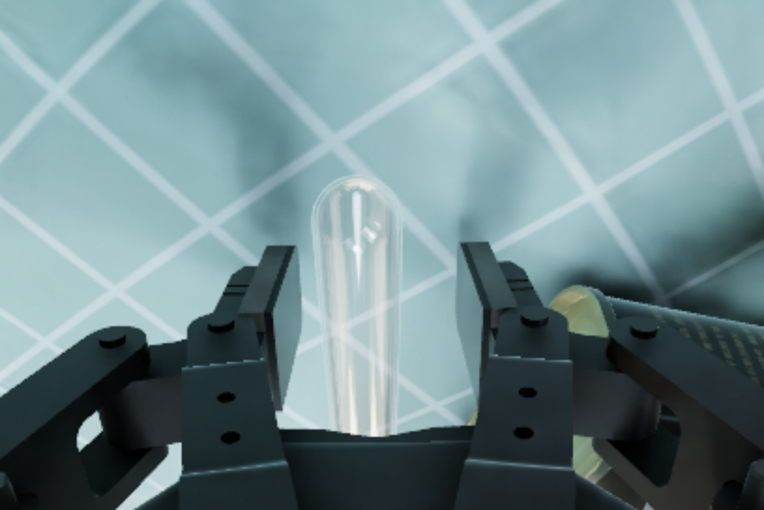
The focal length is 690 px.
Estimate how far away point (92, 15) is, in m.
0.13
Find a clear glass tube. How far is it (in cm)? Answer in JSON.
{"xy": [352, 207], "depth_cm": 14.0}
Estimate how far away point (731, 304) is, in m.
0.18
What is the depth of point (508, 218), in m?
0.16
